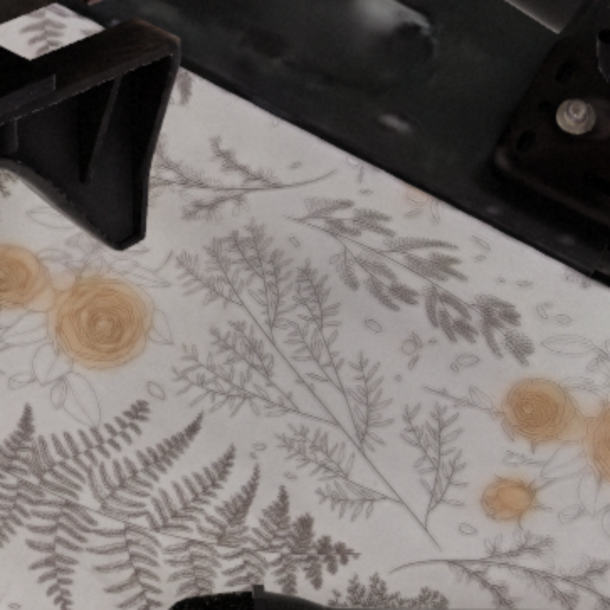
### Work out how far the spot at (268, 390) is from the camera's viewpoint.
1.42 meters

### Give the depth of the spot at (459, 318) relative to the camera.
1.44 meters

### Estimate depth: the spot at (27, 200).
1.45 meters

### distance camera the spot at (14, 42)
1.48 meters

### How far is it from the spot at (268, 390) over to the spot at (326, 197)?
0.09 meters

